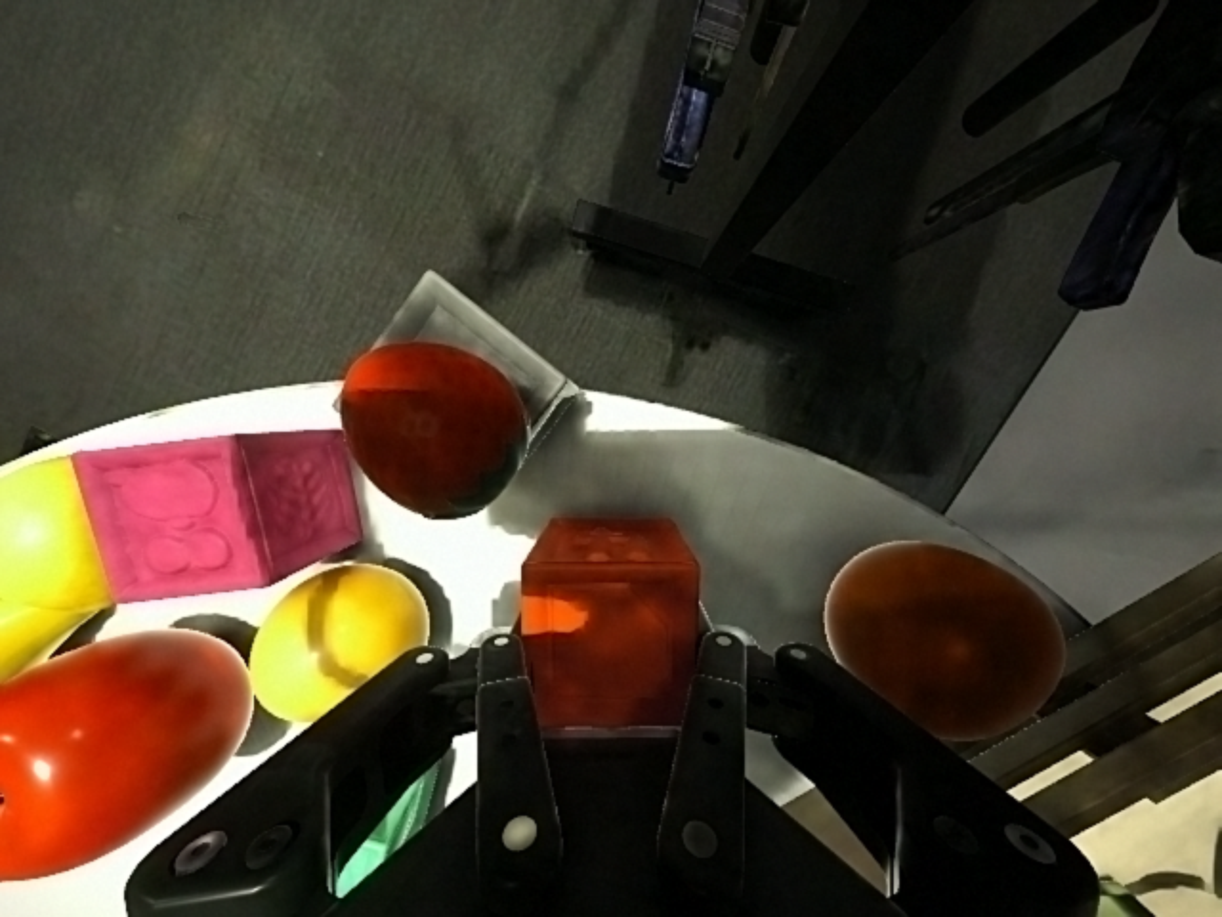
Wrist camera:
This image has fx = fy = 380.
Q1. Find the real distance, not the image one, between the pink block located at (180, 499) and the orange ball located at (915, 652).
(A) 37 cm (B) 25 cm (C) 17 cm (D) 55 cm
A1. B

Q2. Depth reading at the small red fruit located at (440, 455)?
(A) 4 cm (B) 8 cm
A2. B

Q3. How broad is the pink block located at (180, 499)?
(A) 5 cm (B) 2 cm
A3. A

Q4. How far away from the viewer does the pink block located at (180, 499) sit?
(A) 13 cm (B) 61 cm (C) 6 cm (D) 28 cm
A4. A

